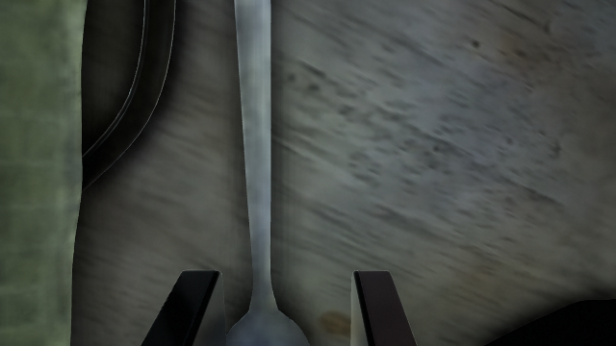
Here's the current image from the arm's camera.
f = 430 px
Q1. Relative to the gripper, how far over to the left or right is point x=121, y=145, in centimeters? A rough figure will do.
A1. left by 4 centimetres

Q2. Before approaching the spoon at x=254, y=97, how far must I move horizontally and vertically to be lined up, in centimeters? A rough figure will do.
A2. left by 1 centimetre, then up by 4 centimetres

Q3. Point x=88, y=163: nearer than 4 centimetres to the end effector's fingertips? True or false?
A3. false

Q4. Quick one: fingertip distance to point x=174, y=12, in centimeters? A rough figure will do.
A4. about 7 centimetres

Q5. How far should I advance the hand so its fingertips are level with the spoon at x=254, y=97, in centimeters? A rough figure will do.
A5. about 3 centimetres

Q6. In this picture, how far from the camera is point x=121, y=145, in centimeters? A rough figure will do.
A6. about 10 centimetres

